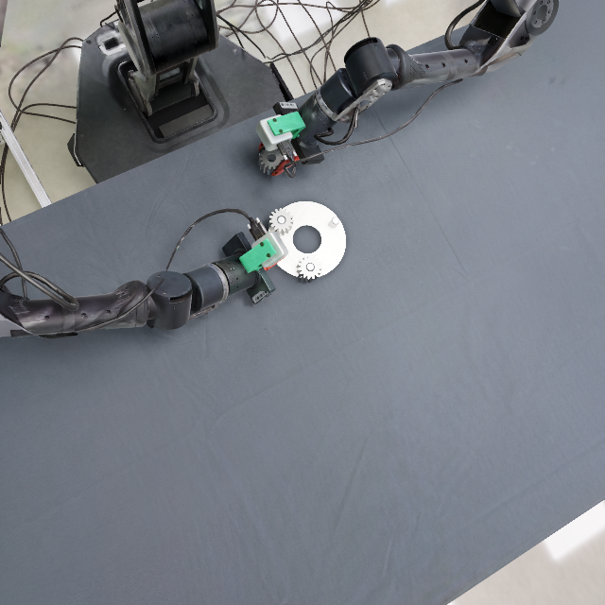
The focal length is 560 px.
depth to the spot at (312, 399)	93.9 cm.
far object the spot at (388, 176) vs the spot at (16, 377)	The spot at (388, 176).
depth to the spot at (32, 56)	187.7 cm.
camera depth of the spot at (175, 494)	88.8 cm.
